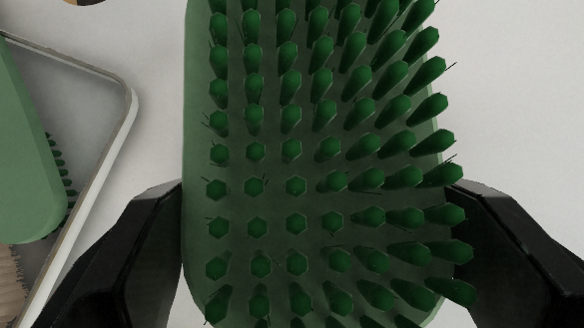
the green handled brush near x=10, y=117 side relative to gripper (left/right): left
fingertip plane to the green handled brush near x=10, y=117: 65 millimeters
